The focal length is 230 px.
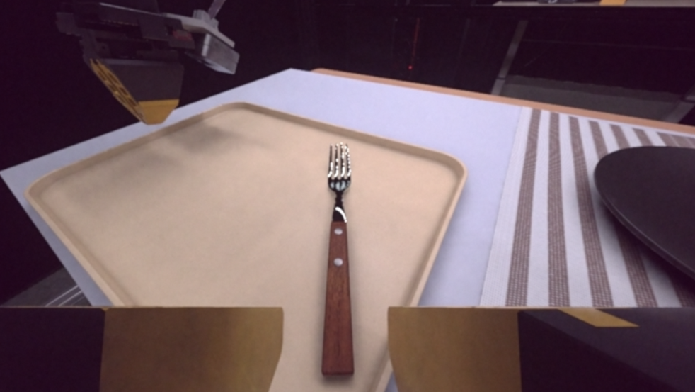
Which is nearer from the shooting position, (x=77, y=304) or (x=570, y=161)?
(x=570, y=161)

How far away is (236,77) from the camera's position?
1.267 metres

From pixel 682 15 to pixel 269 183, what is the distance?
1.217 metres

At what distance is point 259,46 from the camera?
1.388 metres

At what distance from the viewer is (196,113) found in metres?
0.388

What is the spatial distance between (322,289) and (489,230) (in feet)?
0.469

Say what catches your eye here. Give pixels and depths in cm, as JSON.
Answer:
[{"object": "fork", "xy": [343, 346], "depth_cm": 12.1}]

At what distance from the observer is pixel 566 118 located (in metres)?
0.331

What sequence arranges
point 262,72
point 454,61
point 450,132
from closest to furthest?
1. point 450,132
2. point 262,72
3. point 454,61

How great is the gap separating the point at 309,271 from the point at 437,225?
0.353ft

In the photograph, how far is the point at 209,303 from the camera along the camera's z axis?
14.8cm

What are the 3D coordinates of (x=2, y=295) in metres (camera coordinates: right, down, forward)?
(-1.287, 0.369, 0.852)

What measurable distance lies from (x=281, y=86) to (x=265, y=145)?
0.249 m

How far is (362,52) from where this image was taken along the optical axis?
1.511 metres

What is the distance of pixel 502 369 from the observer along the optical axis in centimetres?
2.4

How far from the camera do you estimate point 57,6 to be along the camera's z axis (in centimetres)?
74.5

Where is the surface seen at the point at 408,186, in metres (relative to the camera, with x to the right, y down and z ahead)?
(0.060, -0.009, 0.228)

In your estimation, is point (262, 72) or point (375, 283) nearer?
point (375, 283)
